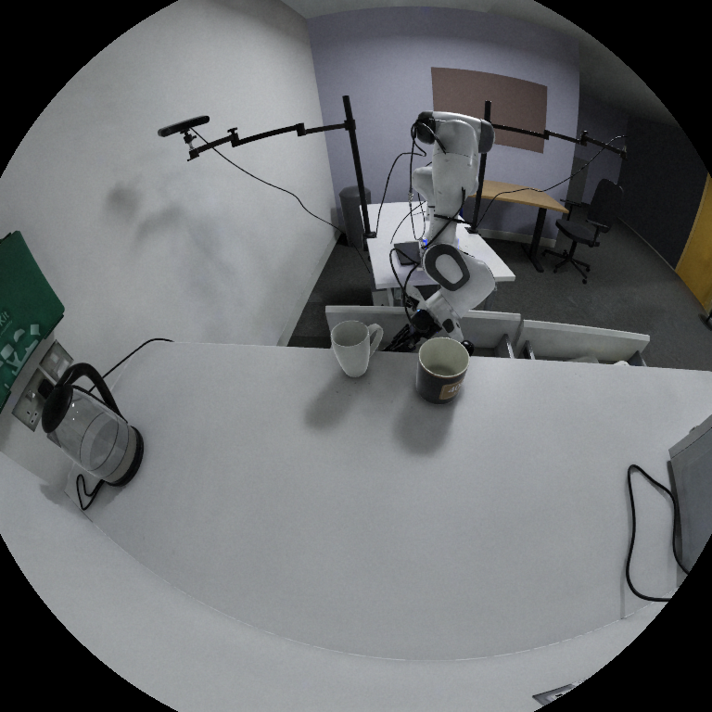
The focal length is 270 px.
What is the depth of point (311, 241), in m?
2.257
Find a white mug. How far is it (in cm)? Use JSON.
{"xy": [356, 352], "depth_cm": 48.3}
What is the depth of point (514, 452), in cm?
40.5
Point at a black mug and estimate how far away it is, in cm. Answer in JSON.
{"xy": [443, 353], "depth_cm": 50.5}
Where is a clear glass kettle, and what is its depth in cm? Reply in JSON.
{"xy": [98, 423], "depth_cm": 36.0}
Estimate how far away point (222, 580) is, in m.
0.303
